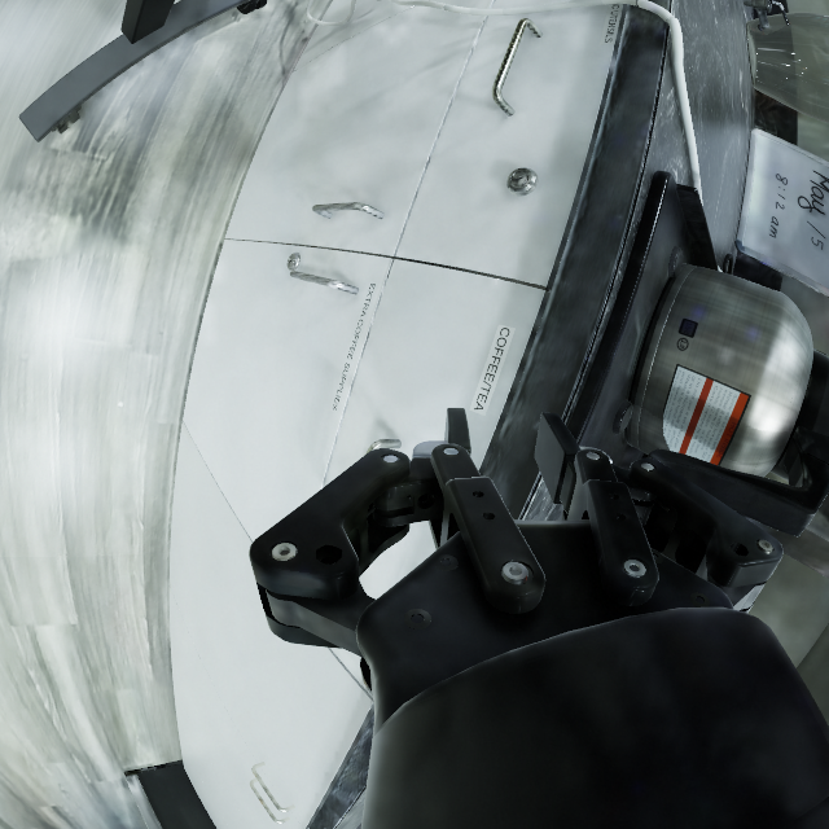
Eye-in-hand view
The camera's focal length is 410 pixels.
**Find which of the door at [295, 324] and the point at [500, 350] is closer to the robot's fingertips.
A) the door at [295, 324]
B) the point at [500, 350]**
B

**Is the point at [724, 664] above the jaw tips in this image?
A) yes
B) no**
B

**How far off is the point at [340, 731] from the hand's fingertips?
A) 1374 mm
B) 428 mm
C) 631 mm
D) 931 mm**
B

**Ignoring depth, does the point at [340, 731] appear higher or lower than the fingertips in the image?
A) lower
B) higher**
A

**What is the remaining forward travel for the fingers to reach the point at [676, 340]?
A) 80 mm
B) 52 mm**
A

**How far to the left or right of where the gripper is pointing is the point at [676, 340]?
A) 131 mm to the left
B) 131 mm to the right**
B

